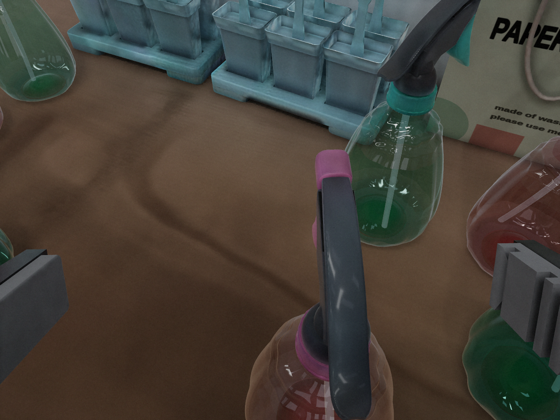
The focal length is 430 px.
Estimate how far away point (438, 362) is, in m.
0.312
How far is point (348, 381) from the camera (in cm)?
14.2
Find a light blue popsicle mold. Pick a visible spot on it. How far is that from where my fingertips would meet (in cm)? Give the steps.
Where the fingertips would meet: pixel (281, 277), depth ≈ 7.8 cm
Light blue popsicle mold: pixel (100, 42), depth ≈ 53.8 cm
Ahead = object depth - fingertip depth = 53.8 - 7.8 = 46.0 cm
Right of the fingertips ≈ -22.4 cm
Down from the fingertips ≈ -22.0 cm
Straight-line distance = √(ahead² + right² + down²) = √(46.0² + (-22.4)² + (-22.0)²) = 55.7 cm
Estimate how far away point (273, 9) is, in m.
0.456
